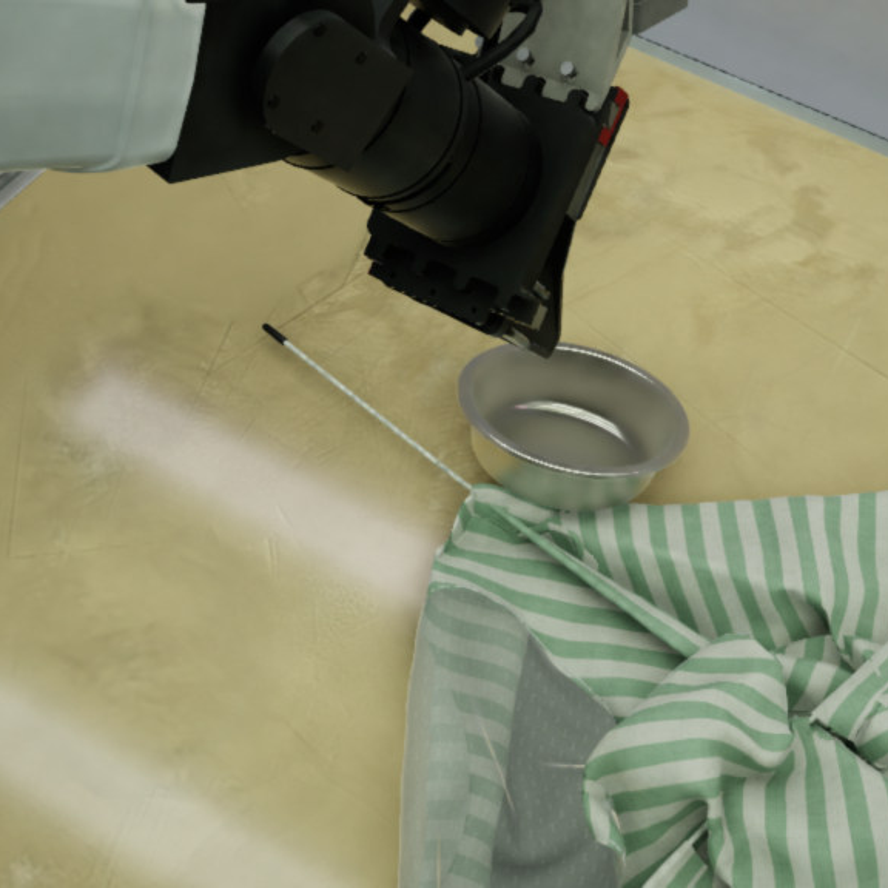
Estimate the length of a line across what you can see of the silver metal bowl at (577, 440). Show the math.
Real size ≈ 11.2 cm
Opposite edges: (471, 427), (689, 427)
Apparent size = 689 − 471 = 218 px
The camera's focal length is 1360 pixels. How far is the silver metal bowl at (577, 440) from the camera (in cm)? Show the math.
Distance = focal length × real size / apparent size = 1360 × 11.2 / 218 = 69.9 cm
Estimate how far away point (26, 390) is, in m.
0.709
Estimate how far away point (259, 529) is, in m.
0.676
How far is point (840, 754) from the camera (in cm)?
57.0
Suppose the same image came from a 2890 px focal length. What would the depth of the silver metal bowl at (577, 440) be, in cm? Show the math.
Distance = focal length × real size / apparent size = 2890 × 11.2 / 218 = 148.5 cm
